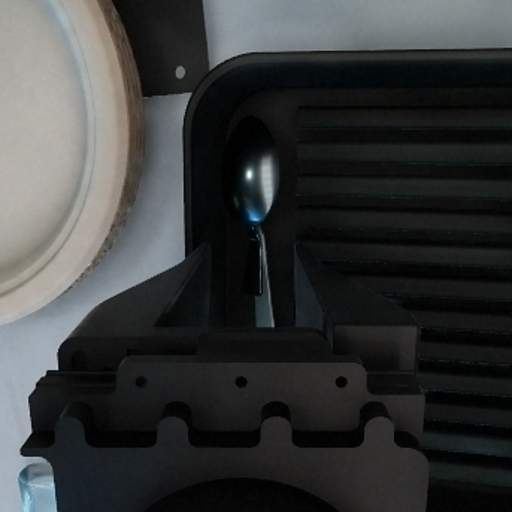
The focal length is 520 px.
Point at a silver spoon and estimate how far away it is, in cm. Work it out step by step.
Pixel: (248, 178)
Opposite edges: (250, 115), (250, 294)
Size in the image = 294 - 115 = 179 px
Actual size ≈ 8.2 cm
Depth = focal length * actual size / size in the image = 520 * 8.2 / 179 = 23.8 cm
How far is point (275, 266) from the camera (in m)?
0.249
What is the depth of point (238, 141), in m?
0.229
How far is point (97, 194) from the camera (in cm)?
23.4
